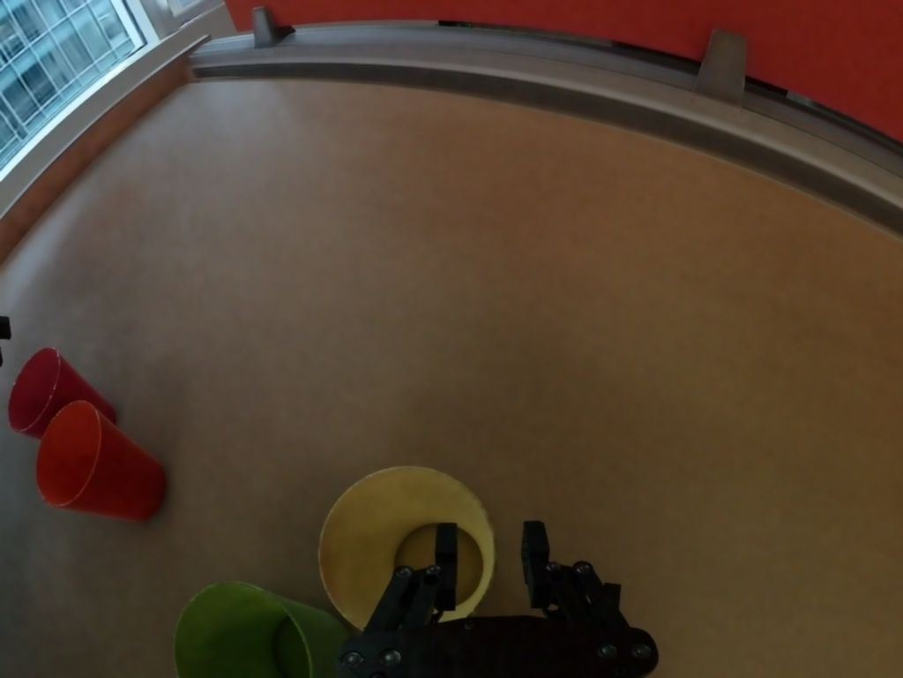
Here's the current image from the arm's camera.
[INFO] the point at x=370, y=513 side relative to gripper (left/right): left
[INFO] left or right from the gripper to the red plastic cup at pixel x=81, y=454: left
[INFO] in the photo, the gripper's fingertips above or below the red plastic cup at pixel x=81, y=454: below
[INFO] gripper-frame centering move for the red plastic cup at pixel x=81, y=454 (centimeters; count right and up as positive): [-29.0, -2.8]
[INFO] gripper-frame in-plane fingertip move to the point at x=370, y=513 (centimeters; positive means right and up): [-5.5, -1.3]
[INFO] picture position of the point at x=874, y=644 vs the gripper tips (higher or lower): lower
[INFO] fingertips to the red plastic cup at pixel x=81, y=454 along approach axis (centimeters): 7.6
